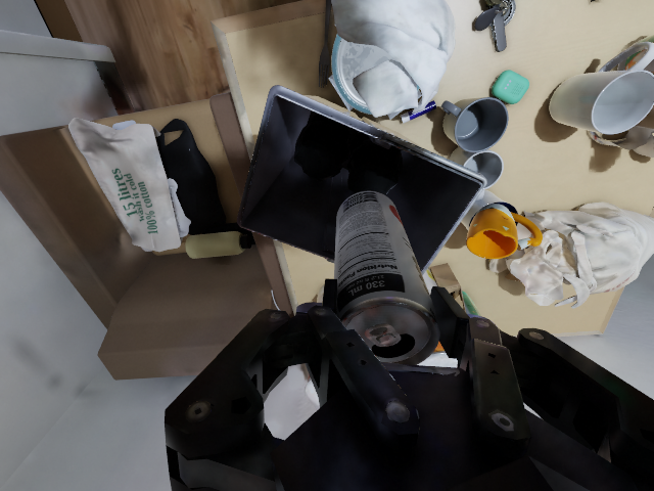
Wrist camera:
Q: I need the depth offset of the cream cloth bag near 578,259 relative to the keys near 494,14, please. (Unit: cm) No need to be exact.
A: 10 cm
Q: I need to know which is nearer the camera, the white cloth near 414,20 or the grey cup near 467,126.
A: the white cloth
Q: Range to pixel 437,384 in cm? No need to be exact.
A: 9 cm
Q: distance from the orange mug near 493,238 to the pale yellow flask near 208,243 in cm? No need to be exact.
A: 83 cm
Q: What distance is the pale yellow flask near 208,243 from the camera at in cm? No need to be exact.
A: 96 cm
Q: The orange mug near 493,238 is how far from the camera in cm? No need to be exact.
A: 59 cm
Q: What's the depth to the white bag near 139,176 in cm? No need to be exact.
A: 87 cm
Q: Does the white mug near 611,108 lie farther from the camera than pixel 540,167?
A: nope
